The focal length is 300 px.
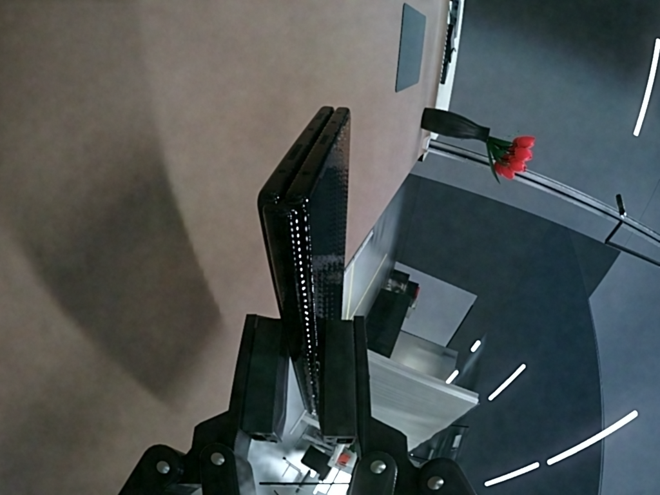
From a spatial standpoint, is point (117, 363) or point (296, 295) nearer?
point (296, 295)

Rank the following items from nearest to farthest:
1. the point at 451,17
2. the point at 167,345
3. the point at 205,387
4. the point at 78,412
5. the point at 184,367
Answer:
the point at 78,412 < the point at 167,345 < the point at 184,367 < the point at 205,387 < the point at 451,17

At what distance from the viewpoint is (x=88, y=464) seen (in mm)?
114

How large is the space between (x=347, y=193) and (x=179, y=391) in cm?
19.8

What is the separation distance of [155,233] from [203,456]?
117 millimetres

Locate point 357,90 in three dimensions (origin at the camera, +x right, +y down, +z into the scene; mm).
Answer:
(33, -187, 323)

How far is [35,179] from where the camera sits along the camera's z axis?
0.074 m

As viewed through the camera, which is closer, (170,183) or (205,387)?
(170,183)

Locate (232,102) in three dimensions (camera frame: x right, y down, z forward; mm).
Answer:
(-60, -89, 163)

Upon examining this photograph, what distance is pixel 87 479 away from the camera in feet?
0.366

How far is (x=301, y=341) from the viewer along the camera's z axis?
9.7 cm

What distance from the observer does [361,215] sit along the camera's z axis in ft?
1.673

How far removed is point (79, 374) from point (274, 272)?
13.9cm

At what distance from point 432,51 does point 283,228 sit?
865 millimetres

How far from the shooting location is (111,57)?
8.4cm

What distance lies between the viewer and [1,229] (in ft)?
0.210

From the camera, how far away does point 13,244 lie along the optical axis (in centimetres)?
7.0

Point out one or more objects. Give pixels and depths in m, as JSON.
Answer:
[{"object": "red tulip bouquet", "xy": [510, 159], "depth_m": 0.712}, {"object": "black vase", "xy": [459, 125], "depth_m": 0.734}]
